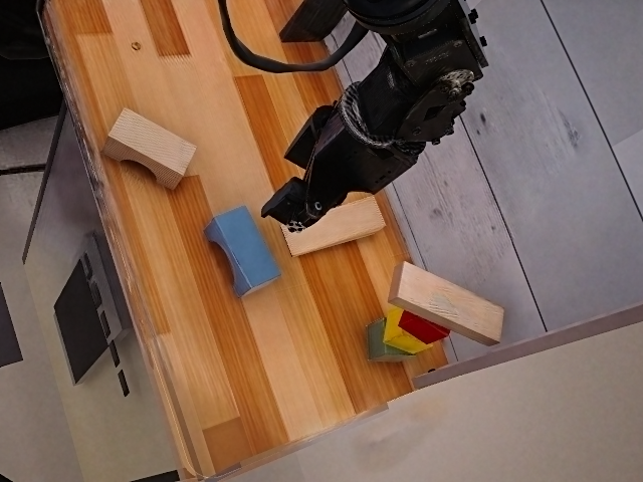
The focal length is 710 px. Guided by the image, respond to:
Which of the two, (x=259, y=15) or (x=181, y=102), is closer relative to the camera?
(x=181, y=102)

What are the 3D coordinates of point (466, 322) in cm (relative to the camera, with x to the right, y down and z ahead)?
(10.4, 5.9, 50.6)

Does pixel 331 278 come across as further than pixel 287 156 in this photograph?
Yes

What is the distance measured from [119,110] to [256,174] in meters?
0.121

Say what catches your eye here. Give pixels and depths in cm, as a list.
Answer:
- yellow block (402, 338): 53.8 cm
- green cube (373, 349): 57.1 cm
- wooden arch (140, 145): 52.1 cm
- blue arch (242, 238): 53.2 cm
- red block (427, 331): 52.0 cm
- plain wood block (421, 301): 49.5 cm

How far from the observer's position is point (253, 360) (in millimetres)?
535

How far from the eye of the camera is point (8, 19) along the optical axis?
0.776 meters

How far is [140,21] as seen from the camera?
0.593m

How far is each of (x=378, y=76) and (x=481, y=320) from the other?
220 mm

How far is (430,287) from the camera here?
50.2 centimetres

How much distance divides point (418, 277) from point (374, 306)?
10.6cm

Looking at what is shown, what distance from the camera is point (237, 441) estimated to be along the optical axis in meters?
0.508

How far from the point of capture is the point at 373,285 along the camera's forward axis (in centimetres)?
60.6

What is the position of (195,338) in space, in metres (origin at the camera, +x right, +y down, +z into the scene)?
(-0.093, 0.072, 0.520)

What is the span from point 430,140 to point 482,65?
6.7 cm

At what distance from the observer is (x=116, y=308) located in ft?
1.916

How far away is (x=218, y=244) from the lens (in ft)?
1.820

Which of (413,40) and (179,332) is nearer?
(413,40)
